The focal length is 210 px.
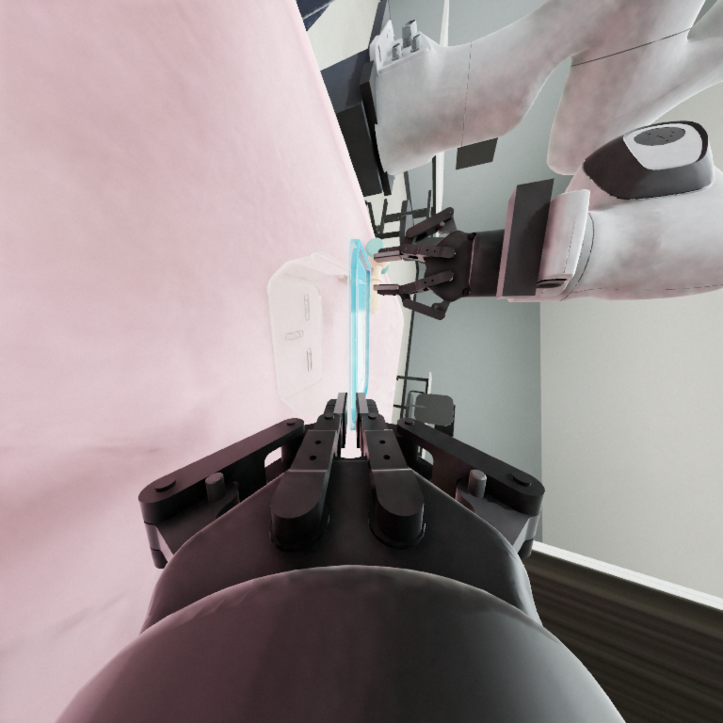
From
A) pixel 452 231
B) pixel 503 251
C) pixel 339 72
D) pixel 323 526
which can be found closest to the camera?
pixel 323 526

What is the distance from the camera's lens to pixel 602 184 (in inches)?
8.18

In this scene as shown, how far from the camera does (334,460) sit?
0.080 metres

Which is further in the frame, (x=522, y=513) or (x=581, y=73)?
(x=581, y=73)

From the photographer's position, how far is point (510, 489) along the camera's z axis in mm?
66

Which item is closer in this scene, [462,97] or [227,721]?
[227,721]

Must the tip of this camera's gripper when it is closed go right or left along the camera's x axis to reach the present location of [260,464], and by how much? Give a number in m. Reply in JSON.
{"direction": "left", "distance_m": 0.034}

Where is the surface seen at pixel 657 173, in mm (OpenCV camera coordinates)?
(256, -163, 181)

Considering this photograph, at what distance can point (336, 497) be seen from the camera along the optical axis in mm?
63

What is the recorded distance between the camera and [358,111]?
33.2cm

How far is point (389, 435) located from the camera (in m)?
0.086

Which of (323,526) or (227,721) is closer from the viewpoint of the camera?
(227,721)

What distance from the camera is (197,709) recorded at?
0.050 feet

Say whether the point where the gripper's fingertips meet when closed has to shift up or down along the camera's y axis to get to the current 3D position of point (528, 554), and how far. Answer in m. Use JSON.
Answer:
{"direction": "down", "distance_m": 0.029}

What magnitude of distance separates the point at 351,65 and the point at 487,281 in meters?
0.464

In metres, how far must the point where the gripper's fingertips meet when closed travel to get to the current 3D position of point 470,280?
0.209

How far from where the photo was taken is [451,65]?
0.306 metres

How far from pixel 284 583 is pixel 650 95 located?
23.35 inches

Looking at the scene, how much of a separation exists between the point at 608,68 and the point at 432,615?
0.567 metres

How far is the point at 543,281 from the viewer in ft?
0.607

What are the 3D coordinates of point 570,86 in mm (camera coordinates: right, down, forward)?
(304, -400, 304)

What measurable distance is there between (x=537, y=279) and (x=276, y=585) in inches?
9.71

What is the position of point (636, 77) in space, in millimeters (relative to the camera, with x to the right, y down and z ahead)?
(351, -361, 266)

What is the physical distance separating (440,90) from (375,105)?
99 mm

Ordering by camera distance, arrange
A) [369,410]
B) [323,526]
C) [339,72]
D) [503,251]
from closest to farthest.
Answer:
[323,526] → [369,410] → [503,251] → [339,72]

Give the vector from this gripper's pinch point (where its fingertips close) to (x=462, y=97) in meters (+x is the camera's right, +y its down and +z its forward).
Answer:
(0.159, -0.432, 0.165)

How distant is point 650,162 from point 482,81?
267mm
